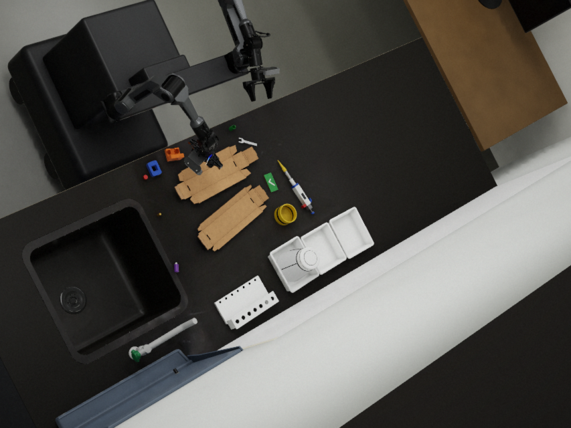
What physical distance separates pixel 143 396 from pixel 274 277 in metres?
0.87

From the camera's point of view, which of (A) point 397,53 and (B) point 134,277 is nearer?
(B) point 134,277

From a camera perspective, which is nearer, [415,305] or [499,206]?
[415,305]

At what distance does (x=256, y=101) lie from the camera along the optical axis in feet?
18.78

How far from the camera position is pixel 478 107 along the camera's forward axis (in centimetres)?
554.7

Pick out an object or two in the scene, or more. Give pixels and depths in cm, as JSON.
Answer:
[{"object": "white bin", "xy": [315, 240], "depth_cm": 459.9}, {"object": "brown cardboard", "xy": [231, 214], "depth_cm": 441.3}, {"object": "white test tube rack", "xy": [241, 295], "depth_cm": 432.9}]

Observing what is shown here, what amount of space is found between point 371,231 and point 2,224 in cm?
166.8

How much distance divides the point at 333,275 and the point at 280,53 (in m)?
1.74

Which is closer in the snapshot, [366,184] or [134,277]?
[134,277]

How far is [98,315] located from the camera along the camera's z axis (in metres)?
4.34

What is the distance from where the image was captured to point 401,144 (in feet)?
16.39

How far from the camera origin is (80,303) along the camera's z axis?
14.149 ft

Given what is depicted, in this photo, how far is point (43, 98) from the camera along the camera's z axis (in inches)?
185.68

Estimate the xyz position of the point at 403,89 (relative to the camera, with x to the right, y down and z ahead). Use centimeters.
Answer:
(56.6, -59.7, 509.4)

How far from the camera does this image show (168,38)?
14.975ft

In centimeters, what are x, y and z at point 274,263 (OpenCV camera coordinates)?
(-4.7, 20.4, 442.7)

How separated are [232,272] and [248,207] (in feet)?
0.97

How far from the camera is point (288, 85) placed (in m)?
5.86
